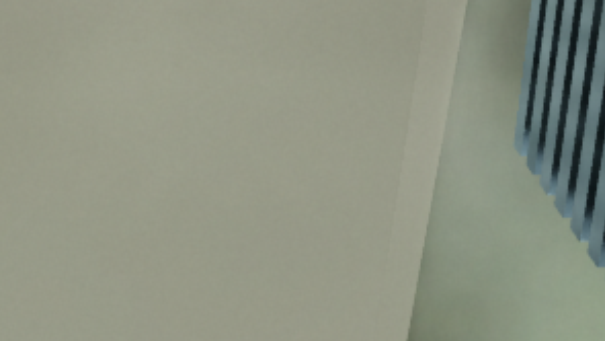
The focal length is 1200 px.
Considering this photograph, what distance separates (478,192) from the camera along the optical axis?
14.0cm

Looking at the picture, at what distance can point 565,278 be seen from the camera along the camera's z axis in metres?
0.150

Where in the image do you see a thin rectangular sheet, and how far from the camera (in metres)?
(144,19), 0.120 metres

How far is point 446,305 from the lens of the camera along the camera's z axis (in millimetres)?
151

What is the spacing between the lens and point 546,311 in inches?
6.02

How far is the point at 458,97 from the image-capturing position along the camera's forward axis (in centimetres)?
13.2

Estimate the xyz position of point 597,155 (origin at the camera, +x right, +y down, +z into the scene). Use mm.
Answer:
(22, -1, 95)

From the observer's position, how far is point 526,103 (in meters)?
0.112

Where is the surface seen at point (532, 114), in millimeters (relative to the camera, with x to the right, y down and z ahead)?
(21, -5, 112)

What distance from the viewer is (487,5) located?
0.125 m

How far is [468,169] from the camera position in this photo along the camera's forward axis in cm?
13.8
